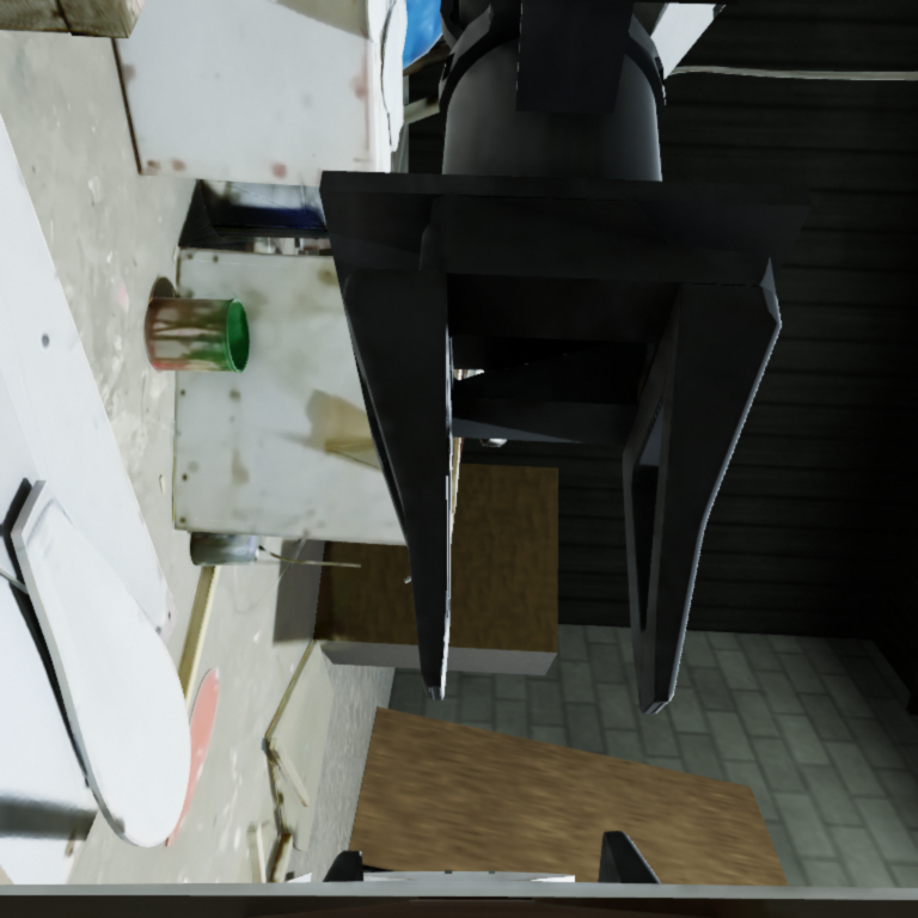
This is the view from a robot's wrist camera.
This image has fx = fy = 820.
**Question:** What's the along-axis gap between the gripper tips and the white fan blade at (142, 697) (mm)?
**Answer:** Still 159 millimeters.

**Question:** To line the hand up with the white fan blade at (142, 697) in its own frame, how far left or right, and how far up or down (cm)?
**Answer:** Go 12.5 centimeters left and 10.8 centimeters down.

